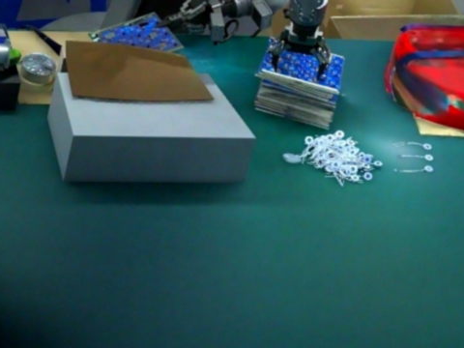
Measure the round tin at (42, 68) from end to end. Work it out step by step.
Real span ≈ 7.5 cm
Endpoints: (20, 68), (55, 68)
Apparent span = 55 - 20 = 35 px
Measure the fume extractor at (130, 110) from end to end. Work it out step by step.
Real span ≈ 38.4 cm
Endpoints: (48, 110), (236, 112)
Apparent span = √((236 - 48)² + (112 - 110)²) = 188 px
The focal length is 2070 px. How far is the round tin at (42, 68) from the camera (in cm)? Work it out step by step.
Depth = focal length × real span / apparent span = 2070 × 7.5 / 35 = 443.6 cm
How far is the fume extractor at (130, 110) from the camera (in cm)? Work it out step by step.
Depth = focal length × real span / apparent span = 2070 × 38.4 / 188 = 422.8 cm
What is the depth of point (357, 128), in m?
4.49
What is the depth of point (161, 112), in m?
4.17
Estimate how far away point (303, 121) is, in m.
4.46
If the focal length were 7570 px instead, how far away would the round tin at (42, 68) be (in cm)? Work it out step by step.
Depth = focal length × real span / apparent span = 7570 × 7.5 / 35 = 1622.1 cm
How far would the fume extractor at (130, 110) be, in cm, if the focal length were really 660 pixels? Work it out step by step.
Depth = focal length × real span / apparent span = 660 × 38.4 / 188 = 134.8 cm
